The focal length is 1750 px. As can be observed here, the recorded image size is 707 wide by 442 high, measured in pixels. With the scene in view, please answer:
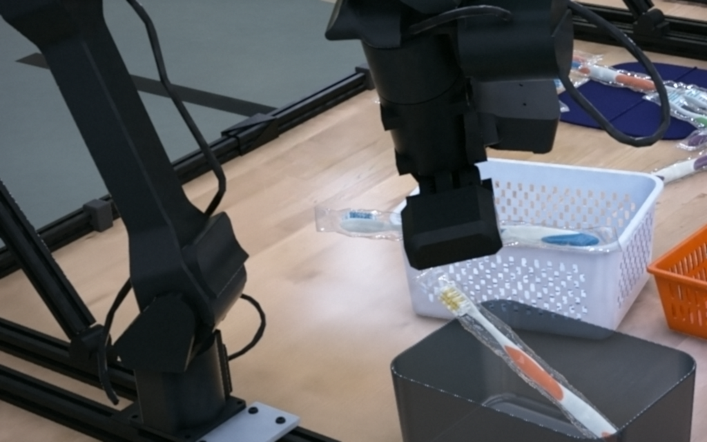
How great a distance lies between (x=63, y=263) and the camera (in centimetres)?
161.5

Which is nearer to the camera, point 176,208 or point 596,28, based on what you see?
point 176,208

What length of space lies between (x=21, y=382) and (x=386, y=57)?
1.535 ft

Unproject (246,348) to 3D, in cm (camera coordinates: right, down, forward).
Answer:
(-8.1, 9.7, 132.9)

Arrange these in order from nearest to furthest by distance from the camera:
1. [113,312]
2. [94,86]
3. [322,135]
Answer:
[94,86]
[113,312]
[322,135]

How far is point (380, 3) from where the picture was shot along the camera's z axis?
3.596 feet

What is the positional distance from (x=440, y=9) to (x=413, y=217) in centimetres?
14.2

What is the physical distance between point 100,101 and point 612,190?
495 millimetres

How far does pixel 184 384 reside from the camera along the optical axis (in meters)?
1.25

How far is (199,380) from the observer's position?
4.126 ft

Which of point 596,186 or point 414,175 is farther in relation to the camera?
point 596,186

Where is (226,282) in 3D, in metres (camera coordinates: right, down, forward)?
(-0.088, 0.043, 1.220)

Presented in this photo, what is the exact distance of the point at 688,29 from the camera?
6.593 ft

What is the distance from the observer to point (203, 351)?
4.117 ft

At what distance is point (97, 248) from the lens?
1.64 meters

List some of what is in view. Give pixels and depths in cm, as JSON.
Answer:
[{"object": "blue toothbrush", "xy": [556, 239], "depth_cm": 123.1}, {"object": "purple toothbrush", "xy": [690, 143], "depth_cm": 171.5}, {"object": "orange basket", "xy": [687, 318], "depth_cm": 137.9}]

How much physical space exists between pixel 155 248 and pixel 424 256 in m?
0.20

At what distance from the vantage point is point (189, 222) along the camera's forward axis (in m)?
1.23
